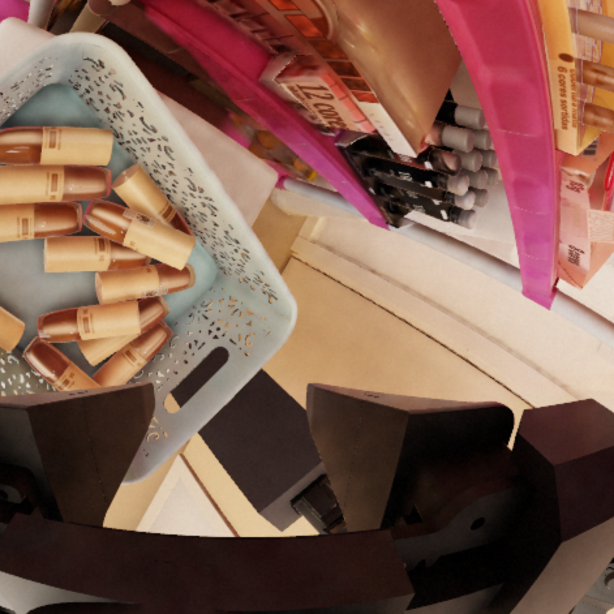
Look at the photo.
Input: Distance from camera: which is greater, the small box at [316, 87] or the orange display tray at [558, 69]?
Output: The small box, it's more distant.
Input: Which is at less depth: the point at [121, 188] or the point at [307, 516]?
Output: Going with the point at [121, 188].
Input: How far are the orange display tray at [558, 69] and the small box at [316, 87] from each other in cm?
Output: approx 25.3 centimeters
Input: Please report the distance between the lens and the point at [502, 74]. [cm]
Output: Its depth is about 14.9 centimeters.
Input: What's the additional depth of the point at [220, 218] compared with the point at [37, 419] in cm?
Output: Depth difference is 17.3 centimeters.
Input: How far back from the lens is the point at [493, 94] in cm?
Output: About 16.5 centimeters from the camera.
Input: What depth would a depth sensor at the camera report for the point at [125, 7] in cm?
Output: It's 22.7 centimeters away.
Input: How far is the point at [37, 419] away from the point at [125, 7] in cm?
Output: 36.5 centimeters
